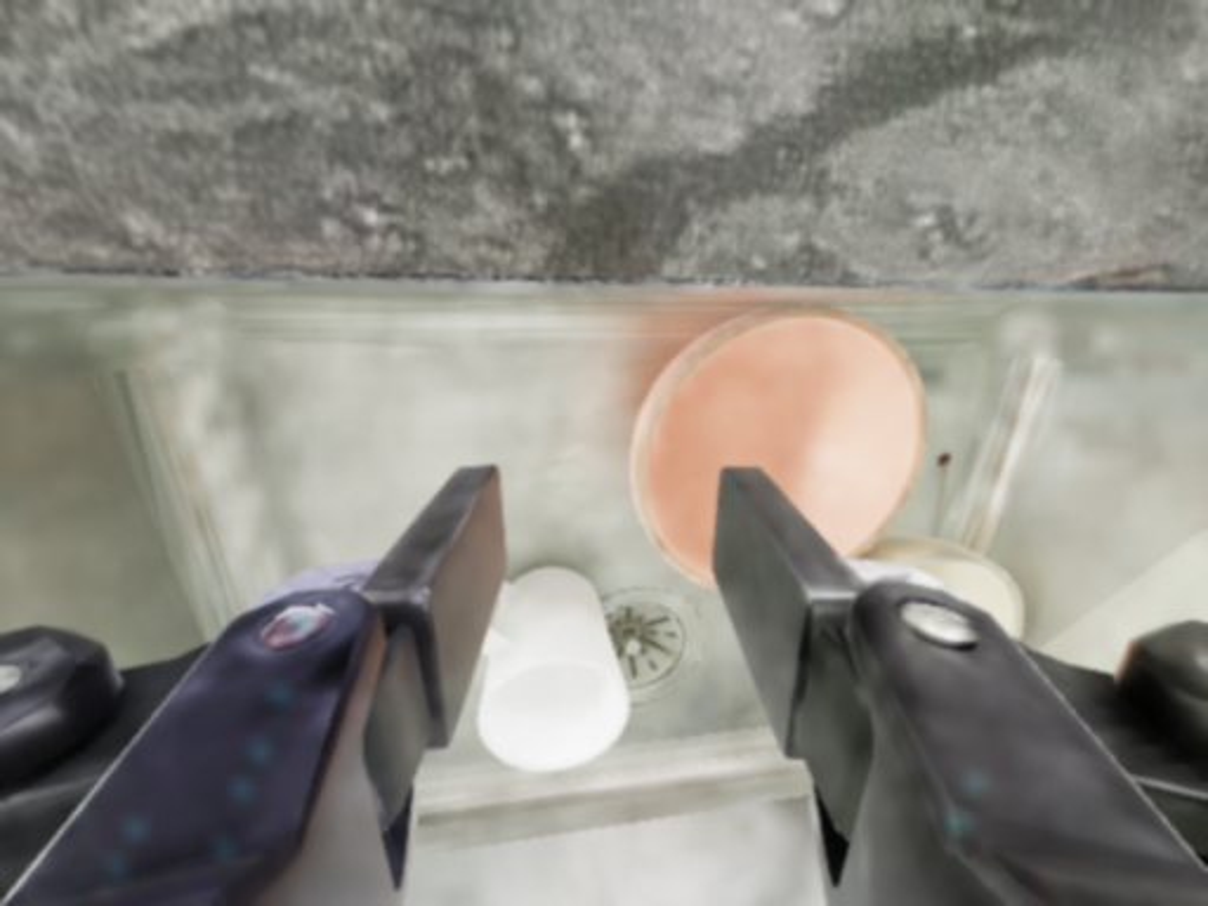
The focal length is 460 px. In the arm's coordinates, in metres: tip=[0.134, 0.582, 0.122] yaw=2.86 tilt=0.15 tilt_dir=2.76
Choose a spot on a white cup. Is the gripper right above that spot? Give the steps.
White cup: pixel (572, 713)
Where the gripper would land: (556, 356)
Gap right in the image: about -0.002 m
Gap up in the image: about -0.206 m
Image right, in the arm's axes = (cos(yaw), sin(yaw)) = (cos(2.86), sin(2.86)) = (-0.961, 0.278)
Image up, in the arm's axes = (-sin(yaw), cos(yaw)) = (-0.278, -0.961)
Move = gap right * image right + gap up * image up = -0.002 * (-0.961, 0.278) + (-0.206) * (-0.278, -0.961) = (0.059, 0.197) m
New position = tip + move = (0.134, 0.582) + (0.059, 0.197) = (0.193, 0.779) m
Distance to move = sqrt(0.059^2 + 0.197^2) = 0.206 m
Lined up (within 0.02 m)? 0.206 >= 0.02, so no
